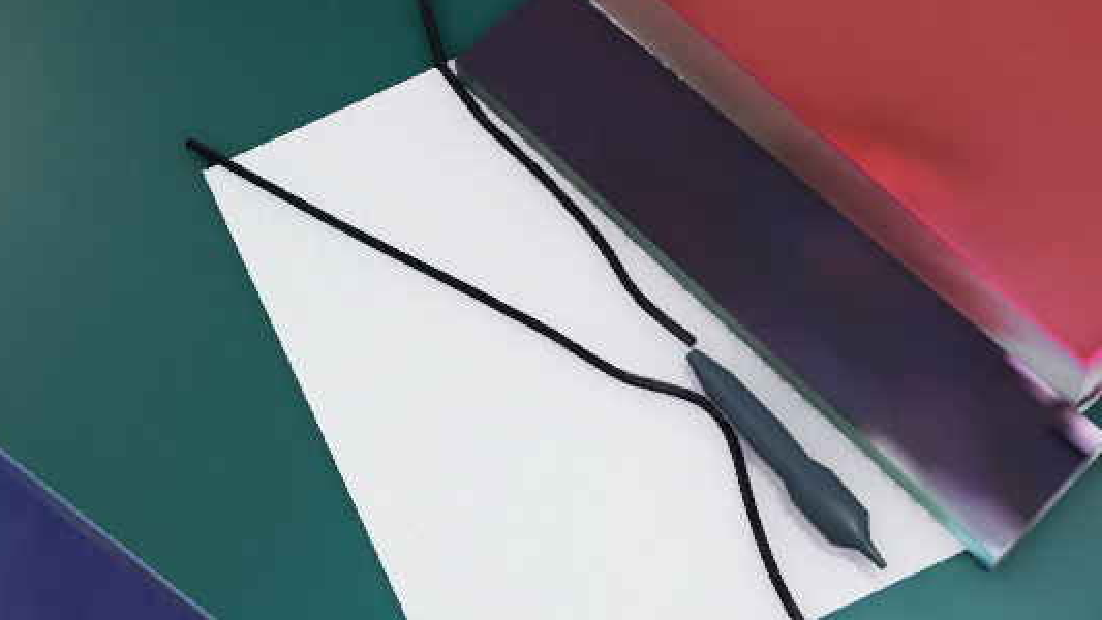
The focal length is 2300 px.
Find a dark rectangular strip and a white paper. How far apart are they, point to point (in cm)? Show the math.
Dark rectangular strip: pixel (943, 370), depth ≈ 88.2 cm
White paper: pixel (424, 404), depth ≈ 92.1 cm
Offset across the image ≈ 20.0 cm
Depth offset = 92.1 - 88.2 = 3.9 cm
Straight-line distance = √(offset across the image² + depth offset²) = √(20.0² + 3.9²) = 20.4 cm
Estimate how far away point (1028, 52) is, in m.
0.951
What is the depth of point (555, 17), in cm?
97.3
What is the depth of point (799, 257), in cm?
91.0
